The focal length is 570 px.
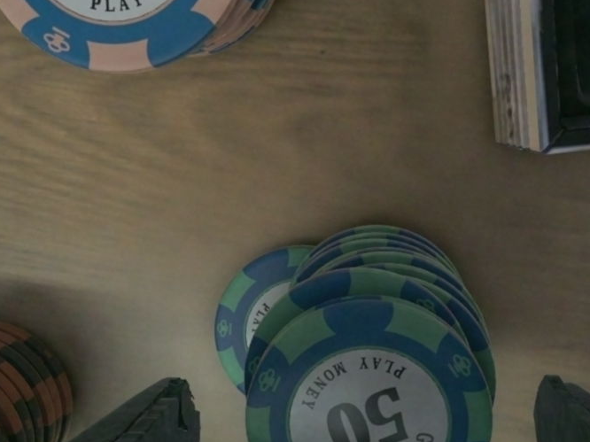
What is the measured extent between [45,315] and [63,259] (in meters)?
0.014

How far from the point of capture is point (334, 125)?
12.2 cm

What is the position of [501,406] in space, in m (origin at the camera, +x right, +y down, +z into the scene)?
(0.048, 0.043, 0.129)

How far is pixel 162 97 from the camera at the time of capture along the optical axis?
0.411 ft

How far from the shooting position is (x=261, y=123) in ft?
0.406

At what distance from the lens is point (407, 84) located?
0.118 metres

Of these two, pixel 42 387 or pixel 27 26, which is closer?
pixel 27 26

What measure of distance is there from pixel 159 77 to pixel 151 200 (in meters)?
0.027

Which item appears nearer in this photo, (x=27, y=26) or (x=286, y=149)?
(x=27, y=26)

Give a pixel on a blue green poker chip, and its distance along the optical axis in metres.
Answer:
(363,416), 0.091 metres

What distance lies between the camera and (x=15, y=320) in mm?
139

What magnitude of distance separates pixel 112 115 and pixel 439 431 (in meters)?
0.092

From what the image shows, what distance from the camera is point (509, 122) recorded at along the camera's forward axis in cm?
10.4

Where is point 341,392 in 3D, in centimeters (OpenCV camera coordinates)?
(0.8, 2.7, 9.1)

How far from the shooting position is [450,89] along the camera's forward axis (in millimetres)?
117

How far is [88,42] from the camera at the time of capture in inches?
3.33

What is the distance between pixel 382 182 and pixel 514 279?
0.120 feet
